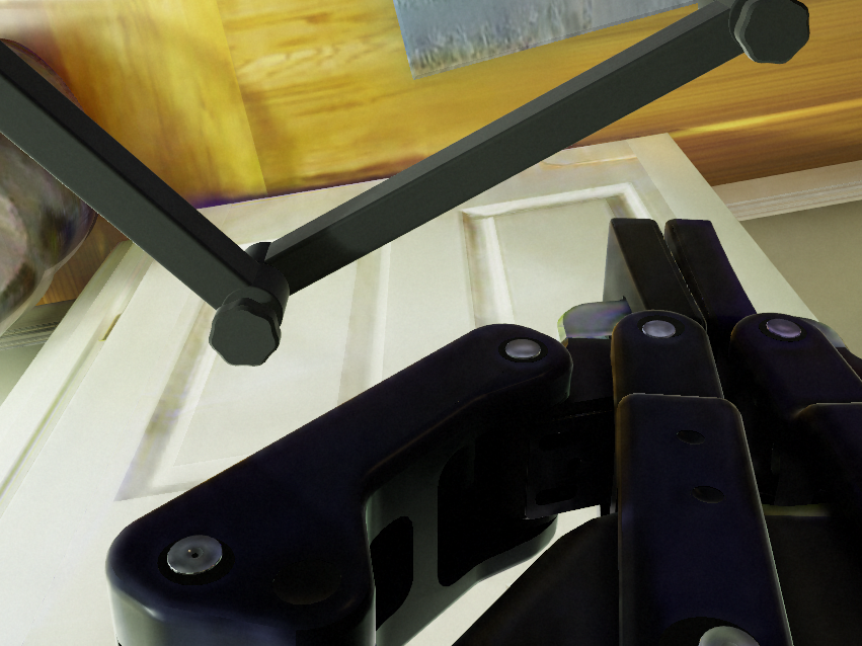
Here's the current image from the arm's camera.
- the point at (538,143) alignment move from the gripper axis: 2 mm left; 63 mm down
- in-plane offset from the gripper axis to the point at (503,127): 17 mm left; 57 mm down
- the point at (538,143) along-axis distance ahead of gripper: 259 mm
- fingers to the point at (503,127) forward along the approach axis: 265 mm
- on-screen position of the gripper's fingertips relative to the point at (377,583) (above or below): above
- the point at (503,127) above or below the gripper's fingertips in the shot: above
